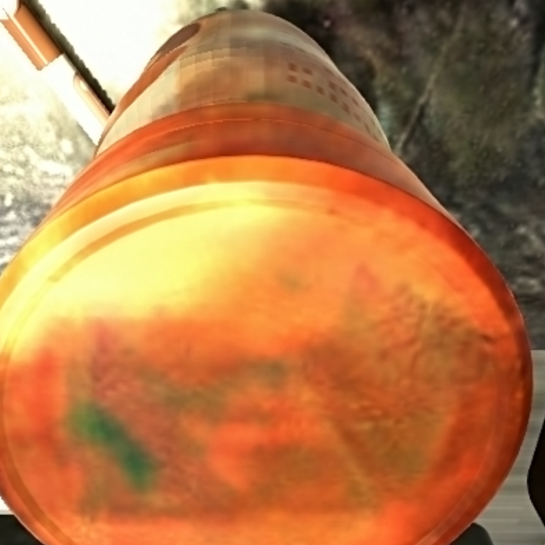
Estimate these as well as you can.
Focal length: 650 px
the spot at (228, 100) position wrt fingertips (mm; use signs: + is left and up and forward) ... (1, 35, 33)
